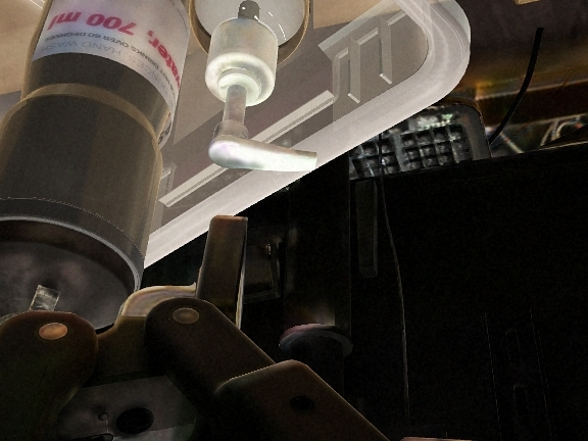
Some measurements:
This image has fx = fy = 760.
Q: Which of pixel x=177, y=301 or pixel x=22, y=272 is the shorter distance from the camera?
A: pixel x=177, y=301
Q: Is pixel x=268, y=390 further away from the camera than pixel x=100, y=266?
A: no
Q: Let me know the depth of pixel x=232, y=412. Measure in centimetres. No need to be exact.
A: 9
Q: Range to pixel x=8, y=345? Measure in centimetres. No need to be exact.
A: 10
